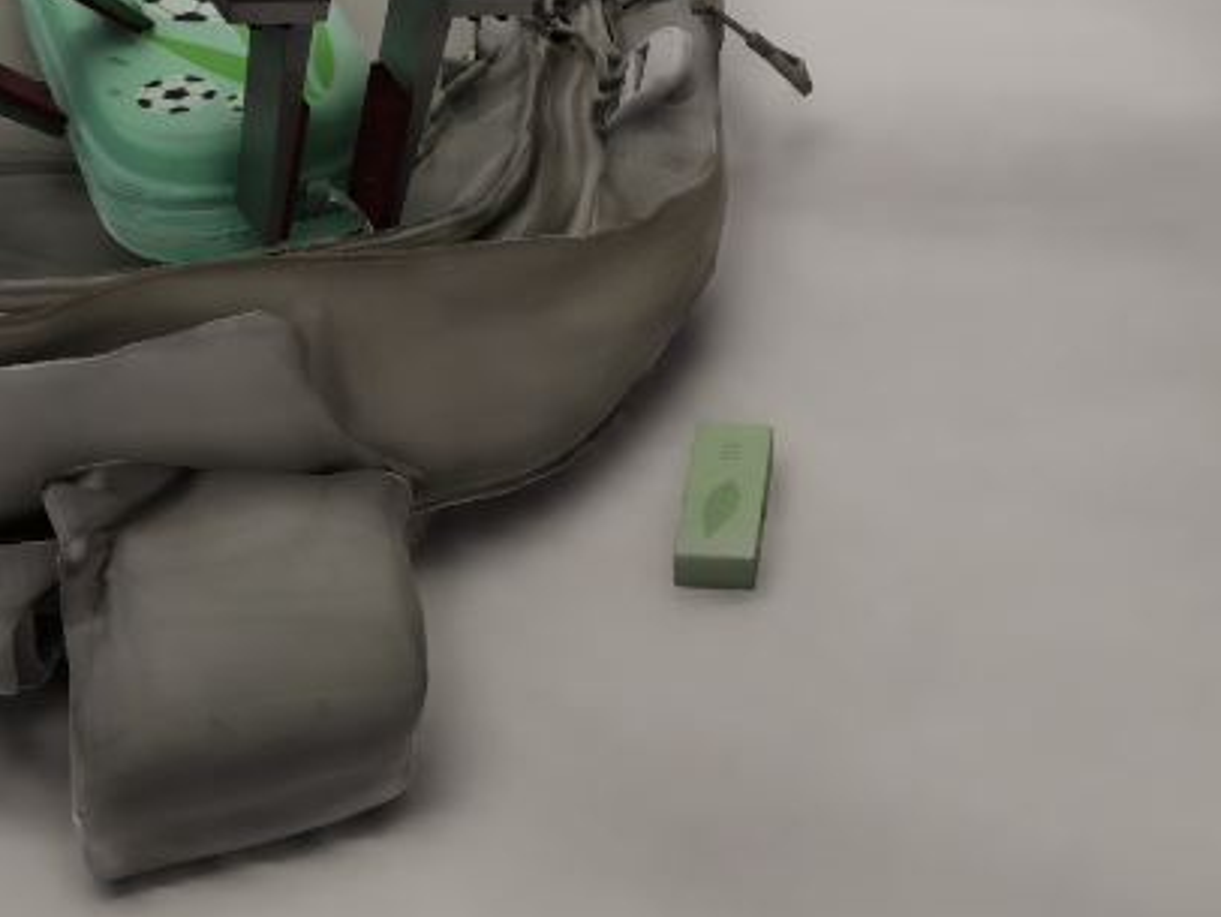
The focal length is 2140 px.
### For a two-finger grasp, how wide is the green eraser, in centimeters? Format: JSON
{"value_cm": 2.2}

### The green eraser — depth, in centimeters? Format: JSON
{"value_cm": 55.7}

